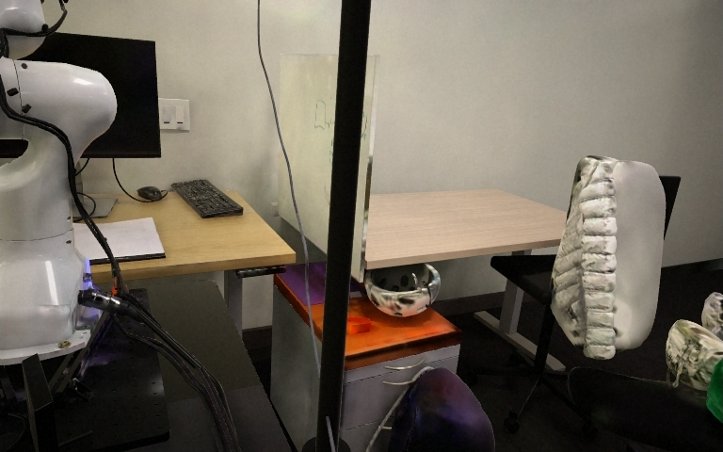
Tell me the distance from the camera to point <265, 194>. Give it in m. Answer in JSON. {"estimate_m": 2.07}
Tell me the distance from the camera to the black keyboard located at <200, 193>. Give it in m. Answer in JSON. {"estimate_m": 1.73}
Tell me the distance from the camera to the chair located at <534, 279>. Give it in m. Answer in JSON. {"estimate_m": 1.78}
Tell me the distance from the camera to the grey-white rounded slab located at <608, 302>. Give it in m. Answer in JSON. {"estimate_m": 1.38}
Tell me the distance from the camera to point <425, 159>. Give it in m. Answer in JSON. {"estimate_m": 2.36}
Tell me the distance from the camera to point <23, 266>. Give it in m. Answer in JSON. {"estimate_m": 0.70}
